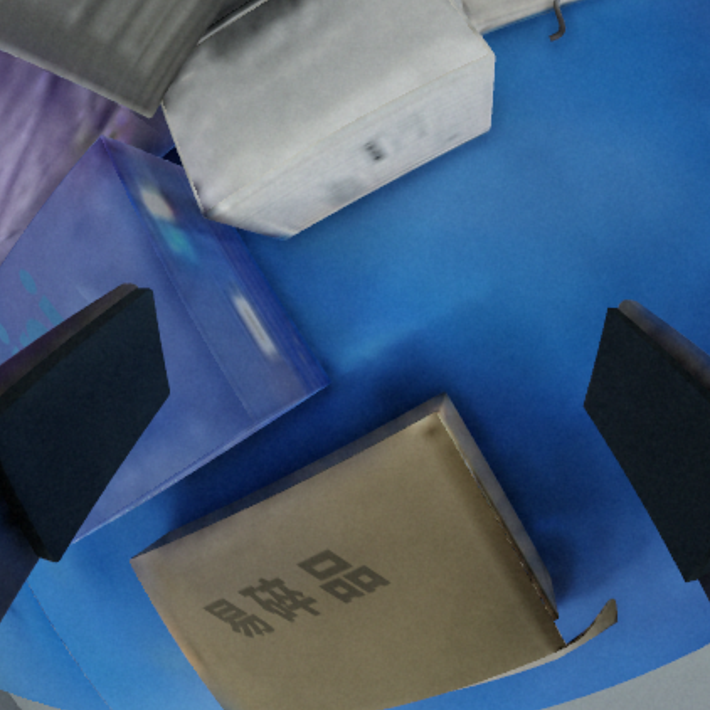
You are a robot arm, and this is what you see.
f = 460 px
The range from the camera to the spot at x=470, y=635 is 212 millimetres.
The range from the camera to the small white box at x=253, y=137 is 178 millimetres.
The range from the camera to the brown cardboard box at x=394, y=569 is 222 millimetres.
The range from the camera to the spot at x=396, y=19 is 156 millimetres.
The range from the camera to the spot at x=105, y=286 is 193 millimetres.
